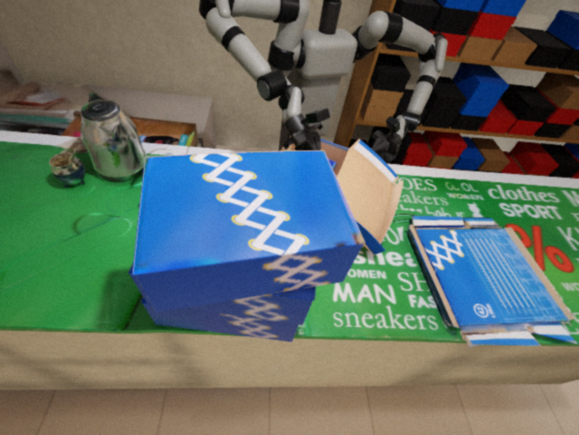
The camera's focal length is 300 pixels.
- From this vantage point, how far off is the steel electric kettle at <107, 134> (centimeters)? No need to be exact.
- 83 cm
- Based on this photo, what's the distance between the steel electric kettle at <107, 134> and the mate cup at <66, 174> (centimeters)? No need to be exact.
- 17 cm
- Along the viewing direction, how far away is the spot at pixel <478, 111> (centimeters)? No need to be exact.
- 209 cm
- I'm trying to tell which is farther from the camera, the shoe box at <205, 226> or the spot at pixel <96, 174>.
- The spot at pixel <96, 174>
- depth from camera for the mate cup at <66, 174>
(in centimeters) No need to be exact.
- 85 cm
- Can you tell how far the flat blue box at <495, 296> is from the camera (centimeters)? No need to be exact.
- 81 cm
